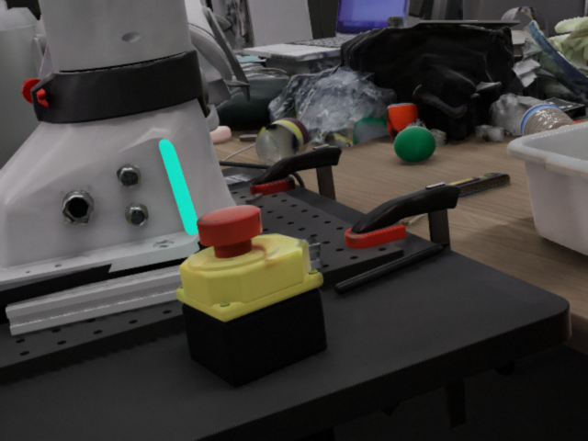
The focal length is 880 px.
Input: Would the stop button at [251, 339] be farther from the viewpoint than point [73, 231]?
Output: No.
Input: Let me know the depth of point [303, 118].
Output: Around 145.5 cm.
Input: Guess how far point [327, 70] is from the lens.
Output: Around 161.2 cm.
Input: Could you figure out which of point [169, 248] and point [495, 220] is farther away?
Output: Point [495, 220].
Input: At what distance from the camera does point [544, 184] appear?
Output: Around 78.8 cm.
Input: What's the distance from my viewpoint to point [510, 197]?
Output: Around 98.4 cm.
